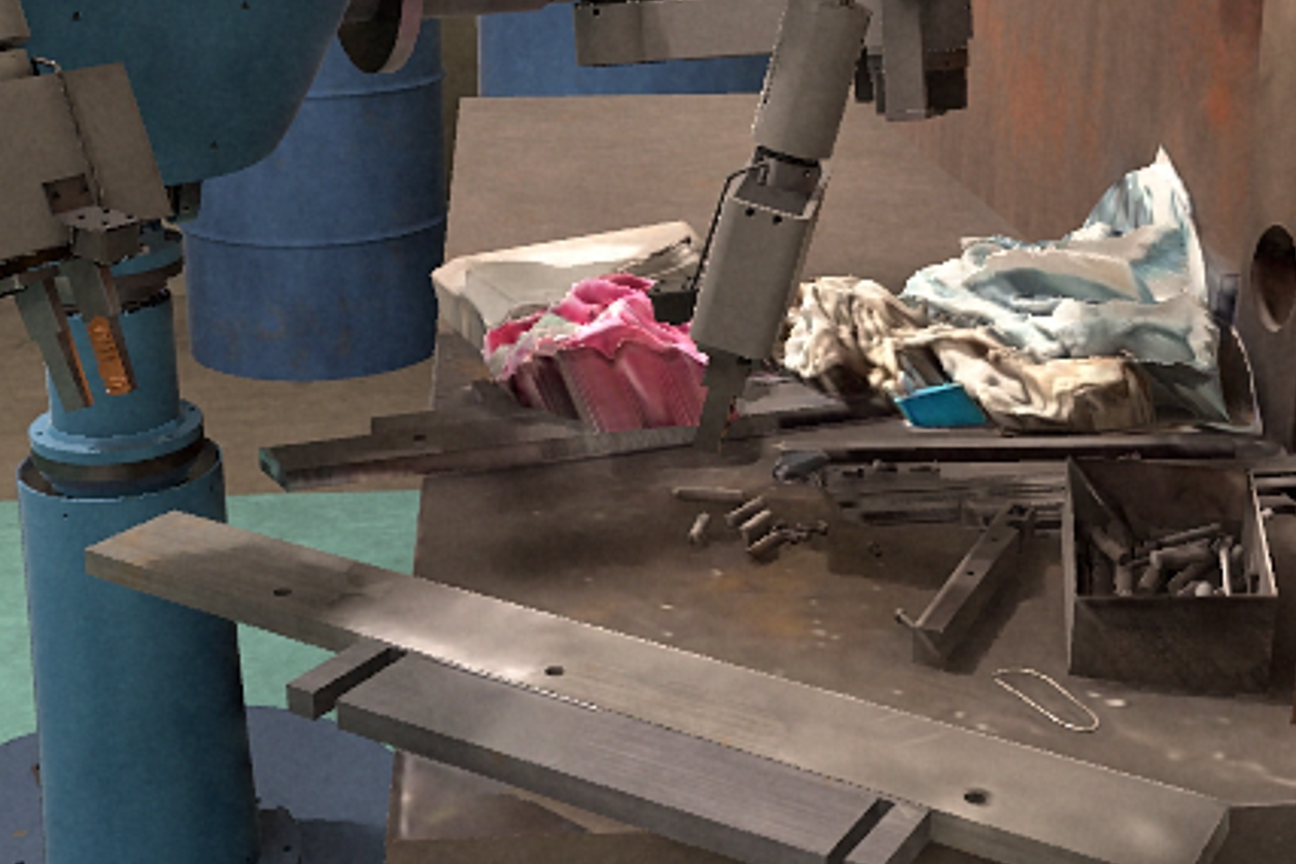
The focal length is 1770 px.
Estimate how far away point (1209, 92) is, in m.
1.244
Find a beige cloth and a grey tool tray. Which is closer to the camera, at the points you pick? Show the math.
Beige cloth: at (932, 348), depth ≈ 120.6 cm
Grey tool tray: at (1181, 658), depth ≈ 83.7 cm
Depths: 83.7 < 120.6
Closer: grey tool tray
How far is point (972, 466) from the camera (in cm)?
110.1
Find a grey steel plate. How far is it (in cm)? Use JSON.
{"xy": [363, 686], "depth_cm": 81.6}
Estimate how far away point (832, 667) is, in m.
0.862
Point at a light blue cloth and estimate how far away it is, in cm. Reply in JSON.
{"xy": [1145, 290], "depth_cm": 124.7}
